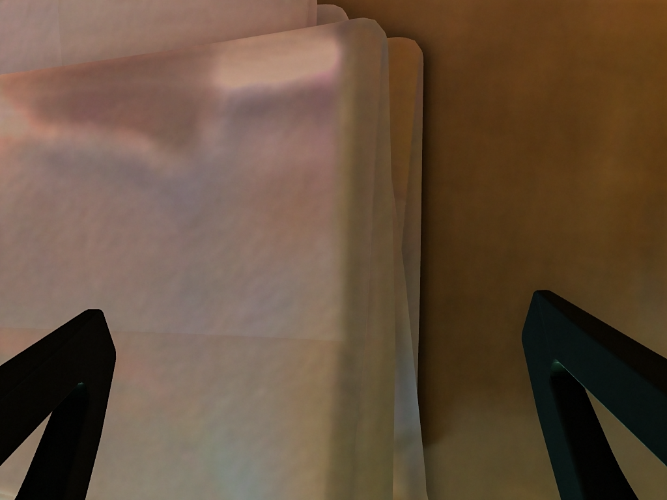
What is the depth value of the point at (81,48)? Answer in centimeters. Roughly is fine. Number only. 16
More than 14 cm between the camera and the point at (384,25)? Yes
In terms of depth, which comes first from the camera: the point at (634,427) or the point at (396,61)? point at (634,427)
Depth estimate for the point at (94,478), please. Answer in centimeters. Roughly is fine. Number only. 16
